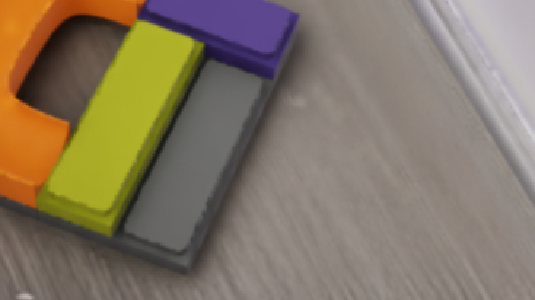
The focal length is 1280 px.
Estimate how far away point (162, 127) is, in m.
0.524
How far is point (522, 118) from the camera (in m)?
0.604
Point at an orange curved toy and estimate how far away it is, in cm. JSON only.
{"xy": [6, 5], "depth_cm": 54.5}
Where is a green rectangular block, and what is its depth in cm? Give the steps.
Location: (124, 133)
Opposite edges: (86, 108), (158, 145)
Span in the image = √((158 - 86)² + (145 - 108)²) = 81 px
Physical span ≈ 3.3 cm
Distance = focal length × physical span / span in the image = 1280 × 3.3 / 81 = 52.1 cm
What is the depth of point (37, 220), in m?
0.516
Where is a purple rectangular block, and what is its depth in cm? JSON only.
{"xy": [225, 22], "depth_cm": 54.9}
